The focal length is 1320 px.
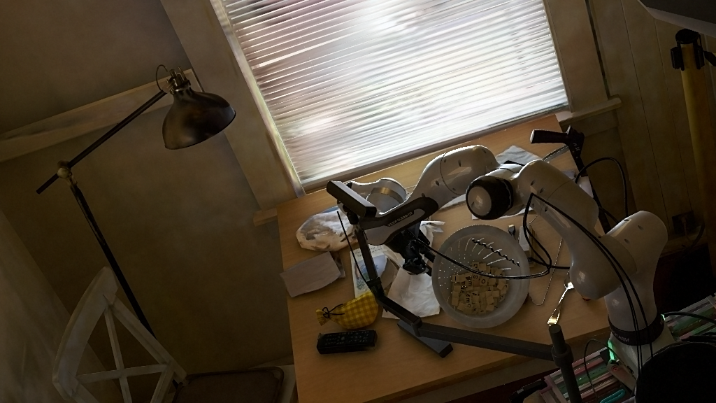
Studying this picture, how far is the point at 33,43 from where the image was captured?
3696mm

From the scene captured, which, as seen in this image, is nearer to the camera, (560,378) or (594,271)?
(594,271)

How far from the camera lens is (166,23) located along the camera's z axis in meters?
3.708

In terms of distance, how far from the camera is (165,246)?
420.9cm

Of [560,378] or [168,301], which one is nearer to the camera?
[560,378]

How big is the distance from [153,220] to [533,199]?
1.540m

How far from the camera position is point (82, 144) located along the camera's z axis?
3.927m

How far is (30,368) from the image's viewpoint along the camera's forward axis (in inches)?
151.97

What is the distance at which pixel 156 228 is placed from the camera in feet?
13.646

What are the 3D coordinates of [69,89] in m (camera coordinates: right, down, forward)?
(-0.832, -0.324, 3.803)

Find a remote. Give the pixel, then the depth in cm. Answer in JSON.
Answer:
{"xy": [363, 344], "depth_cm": 349.8}

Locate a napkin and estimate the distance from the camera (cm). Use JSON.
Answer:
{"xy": [313, 269], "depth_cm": 380.7}

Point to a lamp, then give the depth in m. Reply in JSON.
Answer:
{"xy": [207, 116], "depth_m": 3.550}

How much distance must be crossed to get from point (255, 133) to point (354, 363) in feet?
2.767

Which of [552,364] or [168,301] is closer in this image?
[552,364]

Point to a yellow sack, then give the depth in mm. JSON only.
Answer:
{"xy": [368, 308], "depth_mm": 3567}

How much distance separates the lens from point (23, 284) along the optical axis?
4.020 metres

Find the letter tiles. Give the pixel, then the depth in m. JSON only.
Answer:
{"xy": [463, 297], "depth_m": 3.494}

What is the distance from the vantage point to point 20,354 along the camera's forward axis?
12.538 feet

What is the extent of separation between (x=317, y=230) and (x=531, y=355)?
1201 millimetres

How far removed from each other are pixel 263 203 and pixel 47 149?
682 mm

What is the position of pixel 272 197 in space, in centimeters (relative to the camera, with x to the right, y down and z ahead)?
(-26.8, -1.2, 412.5)

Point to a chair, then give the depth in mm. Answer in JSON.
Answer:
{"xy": [101, 290], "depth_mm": 3825}
